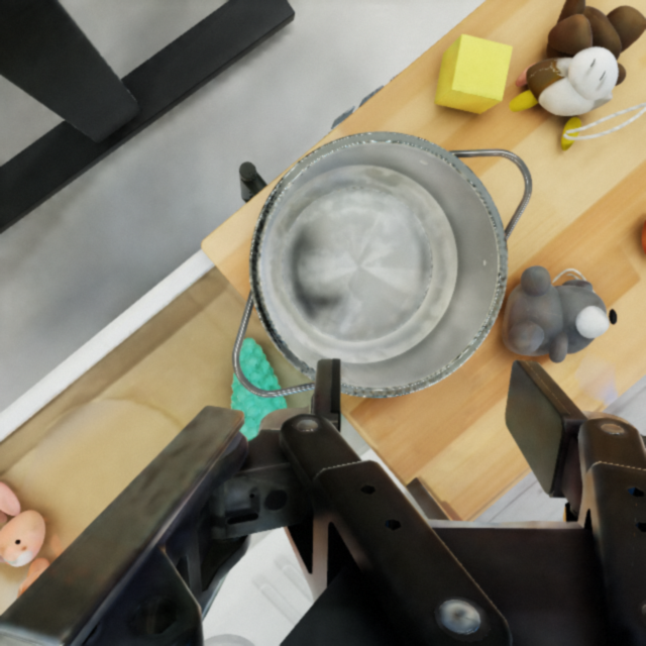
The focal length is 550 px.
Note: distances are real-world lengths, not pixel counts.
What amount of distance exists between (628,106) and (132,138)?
70.1 cm

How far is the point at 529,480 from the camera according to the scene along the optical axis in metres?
0.357

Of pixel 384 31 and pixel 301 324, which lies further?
pixel 384 31

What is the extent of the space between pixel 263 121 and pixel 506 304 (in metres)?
0.633

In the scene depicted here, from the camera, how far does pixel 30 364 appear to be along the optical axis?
85.8 cm

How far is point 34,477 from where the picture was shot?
40.6 cm

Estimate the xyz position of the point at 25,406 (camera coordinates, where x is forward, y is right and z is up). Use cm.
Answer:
(32.7, -17.6, -4.9)

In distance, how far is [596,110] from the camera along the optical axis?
338 mm

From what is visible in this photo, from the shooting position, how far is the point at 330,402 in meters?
0.133

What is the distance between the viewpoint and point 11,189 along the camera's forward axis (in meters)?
0.791

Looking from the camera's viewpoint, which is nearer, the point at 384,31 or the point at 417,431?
the point at 417,431

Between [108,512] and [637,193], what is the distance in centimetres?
36.7

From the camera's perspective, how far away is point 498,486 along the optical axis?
1.184ft

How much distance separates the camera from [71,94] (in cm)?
60.6

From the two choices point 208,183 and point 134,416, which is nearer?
point 134,416

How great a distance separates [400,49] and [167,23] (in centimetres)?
35.7

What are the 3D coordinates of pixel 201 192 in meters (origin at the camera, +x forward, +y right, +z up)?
(0.860, -0.189, 0.203)
